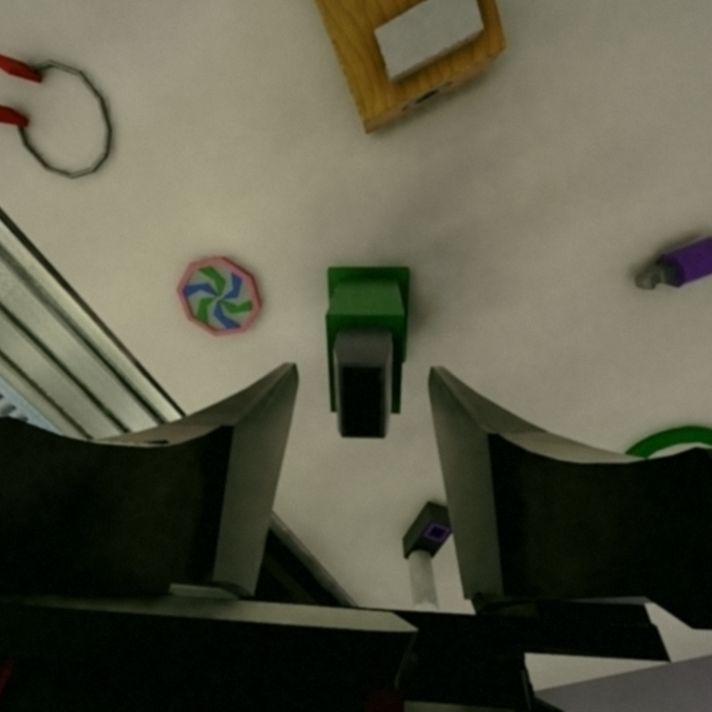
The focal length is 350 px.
Looking down the gripper's axis, the fingertips are behind the spindle by 5.9 cm.
Looking down the gripper's axis, the fingertips are behind the octagonal swirl disc by 6.1 cm.
Looking down the gripper's axis, the fingertips are behind pixel [672, 368] by 4.2 cm.
Looking down the gripper's axis, the fingertips are behind pixel [435, 173] by 9.3 cm.
Measured against the claw, pixel [435, 173] lies right.
